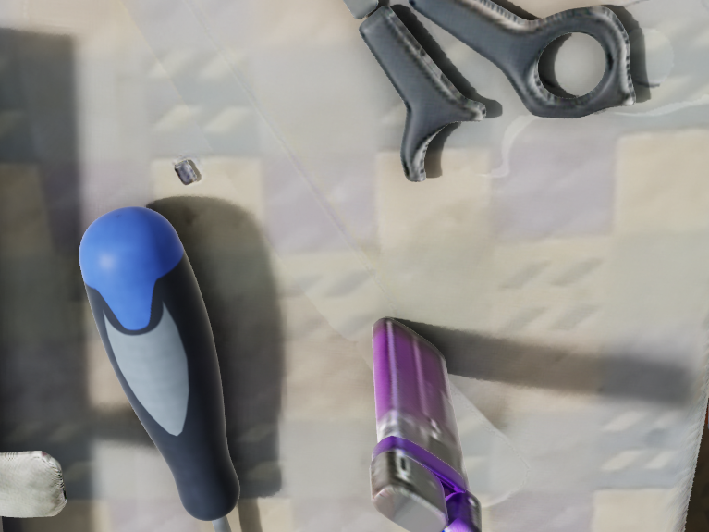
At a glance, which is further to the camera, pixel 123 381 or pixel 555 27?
pixel 123 381

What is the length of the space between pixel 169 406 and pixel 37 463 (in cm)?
3.5

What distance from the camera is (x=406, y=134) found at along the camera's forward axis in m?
0.25

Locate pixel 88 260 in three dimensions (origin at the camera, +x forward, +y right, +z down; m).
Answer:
(0.244, -0.063, -0.001)

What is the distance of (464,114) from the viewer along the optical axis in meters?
0.25

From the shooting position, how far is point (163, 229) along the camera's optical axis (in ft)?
0.81

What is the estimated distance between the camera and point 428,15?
237mm

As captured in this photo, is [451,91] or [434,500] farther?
[451,91]

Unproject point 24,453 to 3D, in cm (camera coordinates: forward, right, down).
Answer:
(25.2, -8.1, 4.6)

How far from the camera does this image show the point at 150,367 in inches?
10.00

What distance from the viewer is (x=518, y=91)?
24.6 cm

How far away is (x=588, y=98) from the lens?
0.810ft

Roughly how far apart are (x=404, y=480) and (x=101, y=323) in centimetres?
8.7

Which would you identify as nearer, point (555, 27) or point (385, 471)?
point (385, 471)

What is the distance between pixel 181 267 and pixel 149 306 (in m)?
0.01

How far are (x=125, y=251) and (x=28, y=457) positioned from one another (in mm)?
58

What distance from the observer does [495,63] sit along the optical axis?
0.797ft
